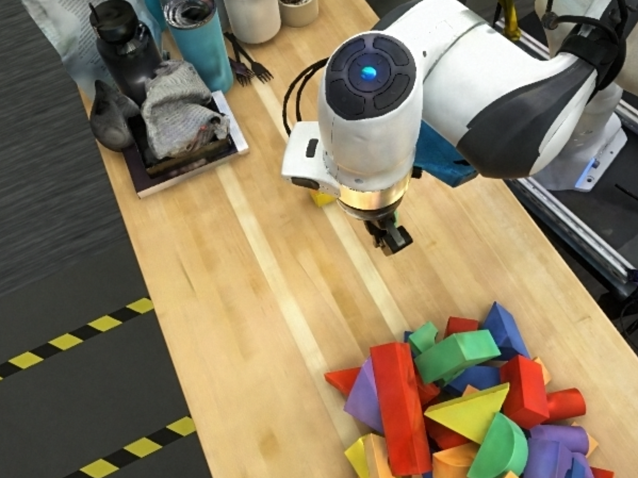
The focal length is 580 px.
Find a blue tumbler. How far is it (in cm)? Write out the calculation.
Location: (181, 10)
Opposite edges: (178, 48), (223, 38)
Size in pixels = √((223 - 178)² + (48 - 38)²) = 46 px
Physical size ≈ 7.8 cm
Distance from the camera = focal length × physical size / size in pixels = 580 × 7.8 / 46 = 98.3 cm
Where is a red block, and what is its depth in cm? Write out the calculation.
Location: (388, 374)
Opposite edges: (388, 344), (412, 474)
Size in pixels = √((412 - 388)² + (474 - 344)²) = 132 px
Physical size ≈ 14.9 cm
Distance from the camera = focal length × physical size / size in pixels = 580 × 14.9 / 132 = 65.5 cm
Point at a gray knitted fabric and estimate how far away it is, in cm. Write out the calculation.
Location: (173, 100)
Opposite edges: (158, 64), (197, 149)
Size in pixels = √((197 - 158)² + (149 - 64)²) = 94 px
Physical size ≈ 16.0 cm
Distance from the camera = focal length × physical size / size in pixels = 580 × 16.0 / 94 = 98.7 cm
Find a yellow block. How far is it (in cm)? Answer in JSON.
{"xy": [460, 413], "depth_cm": 68.1}
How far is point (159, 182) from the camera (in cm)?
98.4
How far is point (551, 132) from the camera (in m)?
0.447
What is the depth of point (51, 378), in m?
1.878
